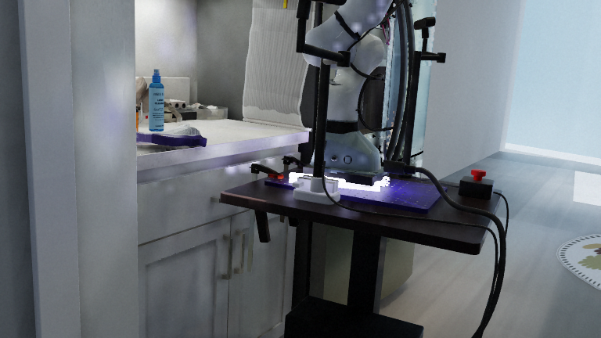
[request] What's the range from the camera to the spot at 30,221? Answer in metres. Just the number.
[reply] 0.96
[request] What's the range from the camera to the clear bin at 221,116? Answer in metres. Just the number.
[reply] 2.06
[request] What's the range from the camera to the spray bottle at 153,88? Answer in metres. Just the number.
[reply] 1.60
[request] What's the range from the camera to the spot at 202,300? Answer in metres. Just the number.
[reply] 1.56
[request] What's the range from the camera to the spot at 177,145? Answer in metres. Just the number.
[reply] 1.33
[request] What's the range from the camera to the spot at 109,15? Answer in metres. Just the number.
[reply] 1.02
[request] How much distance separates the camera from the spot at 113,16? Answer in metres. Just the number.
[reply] 1.03
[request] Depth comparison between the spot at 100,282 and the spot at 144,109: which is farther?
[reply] spot at 144,109
